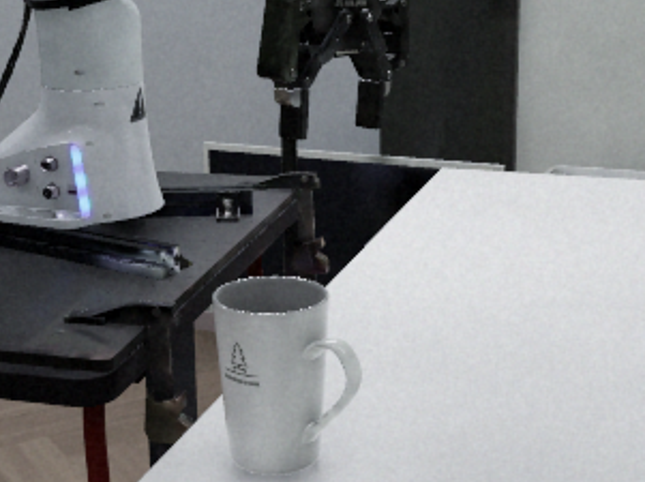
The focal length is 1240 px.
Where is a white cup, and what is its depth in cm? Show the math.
Location: (273, 375)
Opposite edges: (280, 276), (301, 470)
Size in pixels = sqrt((301 - 280)**2 + (470 - 276)**2) = 195 px
Real size ~ 14.3 cm
Distance = focal length * real size / size in pixels = 1240 * 14.3 / 195 = 90.9 cm
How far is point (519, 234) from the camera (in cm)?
147.0
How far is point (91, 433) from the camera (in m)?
1.134
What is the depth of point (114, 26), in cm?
129.4
